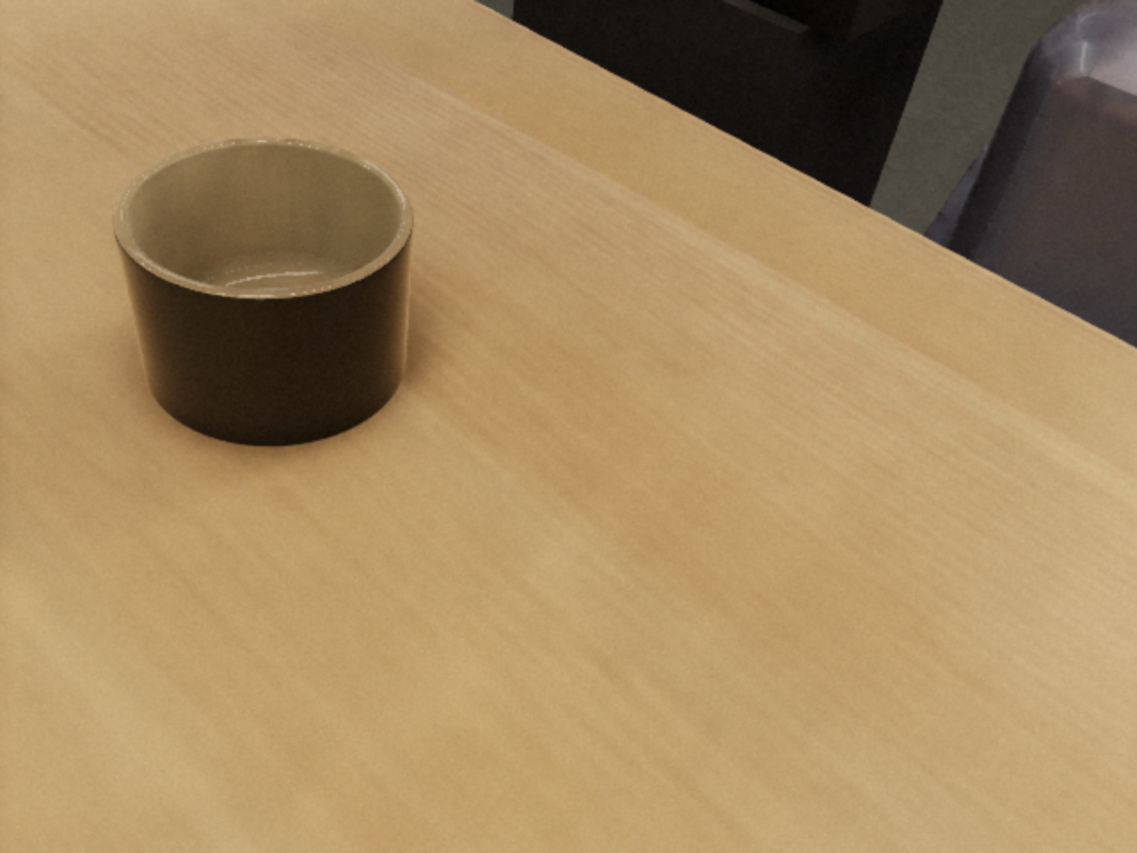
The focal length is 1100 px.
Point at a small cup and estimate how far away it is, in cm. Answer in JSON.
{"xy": [299, 320], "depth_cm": 20.1}
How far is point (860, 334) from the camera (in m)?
0.275
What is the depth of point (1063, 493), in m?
0.242
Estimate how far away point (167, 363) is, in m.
0.212
